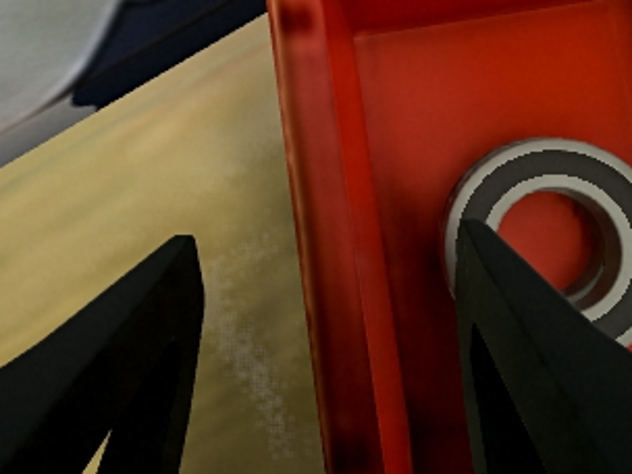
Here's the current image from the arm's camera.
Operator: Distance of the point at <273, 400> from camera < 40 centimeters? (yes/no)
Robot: Yes.
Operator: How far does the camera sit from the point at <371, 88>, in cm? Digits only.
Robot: 19.0
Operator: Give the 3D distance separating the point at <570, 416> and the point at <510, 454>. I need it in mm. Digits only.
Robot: 34
